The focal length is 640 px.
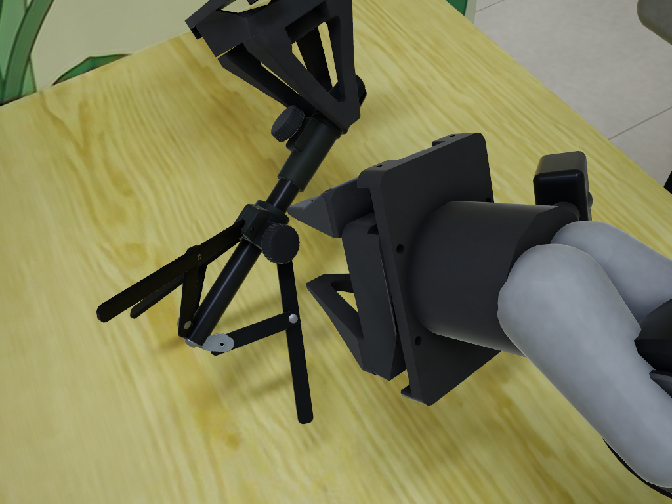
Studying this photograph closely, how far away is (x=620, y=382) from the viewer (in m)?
0.186

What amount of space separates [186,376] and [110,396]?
59mm

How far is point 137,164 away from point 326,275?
1.131 ft

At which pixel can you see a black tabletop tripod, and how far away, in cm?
(313, 143), 38.6 cm

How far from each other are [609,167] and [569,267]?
0.408 m

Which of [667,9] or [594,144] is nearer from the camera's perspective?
[667,9]

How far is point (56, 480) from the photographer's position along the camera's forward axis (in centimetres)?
45.3

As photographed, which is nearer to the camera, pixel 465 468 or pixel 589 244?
pixel 589 244

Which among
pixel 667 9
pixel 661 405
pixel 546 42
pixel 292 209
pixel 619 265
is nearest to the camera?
pixel 661 405

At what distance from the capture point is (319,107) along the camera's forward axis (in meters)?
0.375

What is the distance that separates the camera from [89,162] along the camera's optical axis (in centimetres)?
63.1

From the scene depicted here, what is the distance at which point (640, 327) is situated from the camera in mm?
201

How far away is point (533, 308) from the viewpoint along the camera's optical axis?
20.6 centimetres

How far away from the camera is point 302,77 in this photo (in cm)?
36.0

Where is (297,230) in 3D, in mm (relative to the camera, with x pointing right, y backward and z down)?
(-34, -561, -19)

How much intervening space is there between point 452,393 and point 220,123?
1.173 feet

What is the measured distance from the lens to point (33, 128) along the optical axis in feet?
2.187

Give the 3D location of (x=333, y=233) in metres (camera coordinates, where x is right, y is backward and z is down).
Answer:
(-0.001, -0.265, -0.008)
